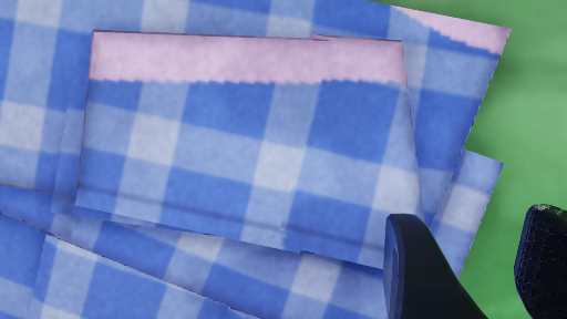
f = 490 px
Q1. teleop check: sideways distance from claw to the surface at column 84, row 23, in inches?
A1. 4.2 inches left

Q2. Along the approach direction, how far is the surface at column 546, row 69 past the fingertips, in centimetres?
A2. ~7.0 centimetres

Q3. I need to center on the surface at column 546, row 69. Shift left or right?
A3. Right

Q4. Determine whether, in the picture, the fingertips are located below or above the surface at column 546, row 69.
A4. Below

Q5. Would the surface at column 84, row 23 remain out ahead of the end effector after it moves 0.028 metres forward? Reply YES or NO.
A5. YES

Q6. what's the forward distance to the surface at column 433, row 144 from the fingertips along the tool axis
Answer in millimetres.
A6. ~51 millimetres

